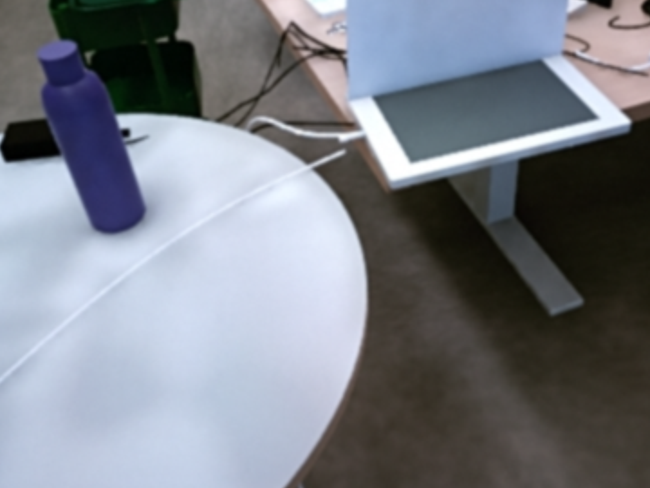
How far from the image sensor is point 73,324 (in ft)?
2.878

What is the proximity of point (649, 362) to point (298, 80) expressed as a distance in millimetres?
1552

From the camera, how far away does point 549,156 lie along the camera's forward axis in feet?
7.213

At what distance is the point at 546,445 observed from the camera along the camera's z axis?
4.993 ft

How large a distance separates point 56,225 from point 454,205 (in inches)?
50.98

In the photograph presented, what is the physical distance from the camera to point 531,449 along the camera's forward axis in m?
1.520

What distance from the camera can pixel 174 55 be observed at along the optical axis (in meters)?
2.036

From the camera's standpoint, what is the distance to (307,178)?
103.2cm

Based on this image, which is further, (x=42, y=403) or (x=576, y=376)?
(x=576, y=376)

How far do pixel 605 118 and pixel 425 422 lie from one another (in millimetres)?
803

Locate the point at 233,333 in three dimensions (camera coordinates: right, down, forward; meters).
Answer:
(-0.102, 0.100, 0.842)

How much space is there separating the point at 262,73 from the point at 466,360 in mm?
1460

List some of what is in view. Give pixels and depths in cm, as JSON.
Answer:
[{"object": "white keyboard", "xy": [333, 4], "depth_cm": 140.4}, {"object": "purple flask", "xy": [85, 109], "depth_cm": 85.9}, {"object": "laptop", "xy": [470, 2], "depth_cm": 110.0}]

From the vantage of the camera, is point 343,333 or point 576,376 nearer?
point 343,333

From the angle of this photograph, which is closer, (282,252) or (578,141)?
(282,252)

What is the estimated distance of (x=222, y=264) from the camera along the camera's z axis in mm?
924

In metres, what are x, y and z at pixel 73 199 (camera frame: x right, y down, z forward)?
(-0.350, -0.062, 1.049)

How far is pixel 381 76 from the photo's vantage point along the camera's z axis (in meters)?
1.131
